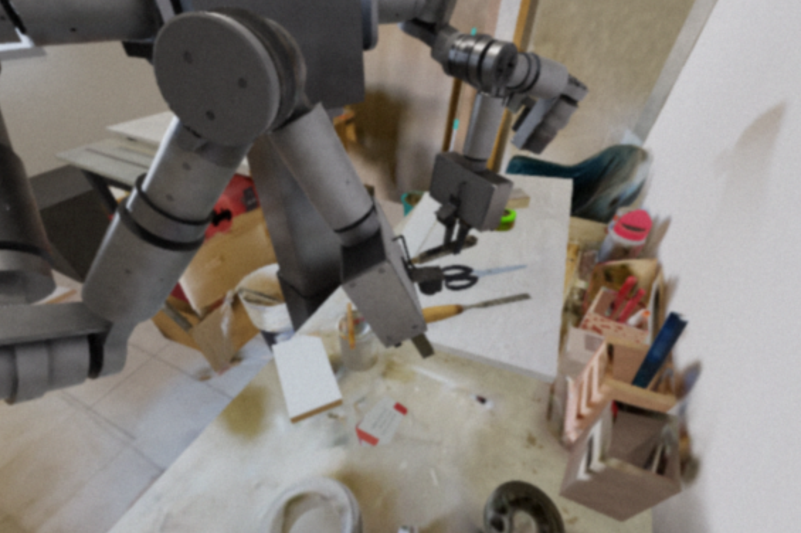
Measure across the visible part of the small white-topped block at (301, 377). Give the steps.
Physical size ≈ 8.7 cm
Edges: (280, 385), (331, 368)
Size in the image = √((331 - 280)² + (385 - 368)²) = 54 px
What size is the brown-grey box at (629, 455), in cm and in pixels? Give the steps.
Physical size ≈ 15.3 cm
Edges: (613, 518), (643, 406)
Size in the image = √((643 - 613)² + (518 - 406)²) = 116 px
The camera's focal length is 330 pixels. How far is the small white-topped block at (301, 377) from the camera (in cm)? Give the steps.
Distance from the camera = focal length × physical size / size in the image = 330 × 8.7 / 54 = 53.2 cm
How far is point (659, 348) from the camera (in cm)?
45.2
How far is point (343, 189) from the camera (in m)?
0.269
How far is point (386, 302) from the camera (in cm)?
27.6
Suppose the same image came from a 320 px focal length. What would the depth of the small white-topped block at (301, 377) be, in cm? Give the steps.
Distance from the camera = focal length × physical size / size in the image = 320 × 8.7 / 54 = 51.6 cm
